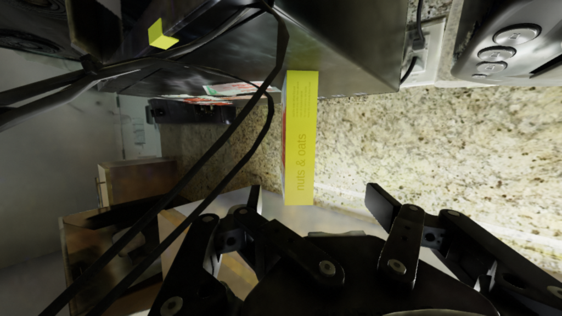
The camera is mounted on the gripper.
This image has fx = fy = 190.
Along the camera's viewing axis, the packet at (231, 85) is 29 centimetres out.
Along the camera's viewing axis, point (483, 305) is 6 centimetres out.
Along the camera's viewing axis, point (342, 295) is 7 centimetres out.
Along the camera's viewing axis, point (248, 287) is 28 centimetres out.
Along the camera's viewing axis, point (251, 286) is 27 centimetres out.
